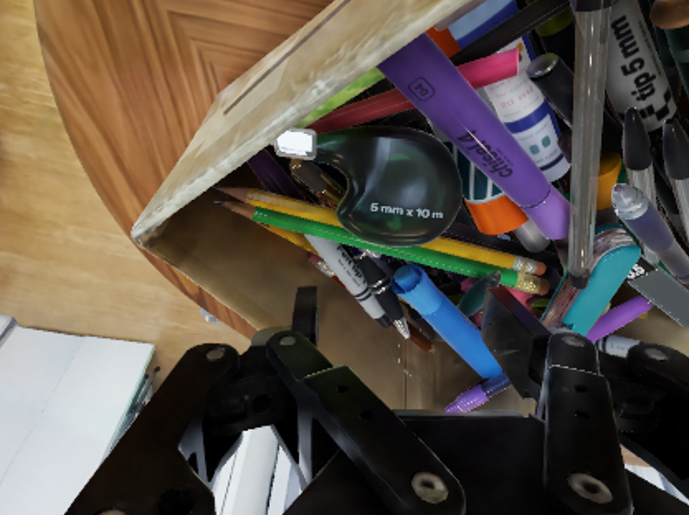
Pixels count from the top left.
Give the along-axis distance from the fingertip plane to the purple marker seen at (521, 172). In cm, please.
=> 1.1
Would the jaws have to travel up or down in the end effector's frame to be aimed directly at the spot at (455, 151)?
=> up
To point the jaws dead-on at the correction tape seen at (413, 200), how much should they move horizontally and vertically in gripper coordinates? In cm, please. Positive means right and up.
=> (1.0, 3.5)
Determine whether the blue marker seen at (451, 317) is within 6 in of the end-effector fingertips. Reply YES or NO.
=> YES
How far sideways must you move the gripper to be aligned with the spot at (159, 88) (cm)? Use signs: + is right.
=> -11.6
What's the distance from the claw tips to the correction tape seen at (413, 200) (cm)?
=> 4.4
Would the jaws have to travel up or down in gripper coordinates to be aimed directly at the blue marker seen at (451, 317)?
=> down
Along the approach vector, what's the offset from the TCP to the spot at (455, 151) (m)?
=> 0.035
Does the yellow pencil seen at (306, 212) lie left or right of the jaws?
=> left
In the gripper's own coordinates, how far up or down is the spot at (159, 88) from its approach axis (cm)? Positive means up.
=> 8.1
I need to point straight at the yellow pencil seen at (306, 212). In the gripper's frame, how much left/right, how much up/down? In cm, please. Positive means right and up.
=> (-3.5, 2.8)
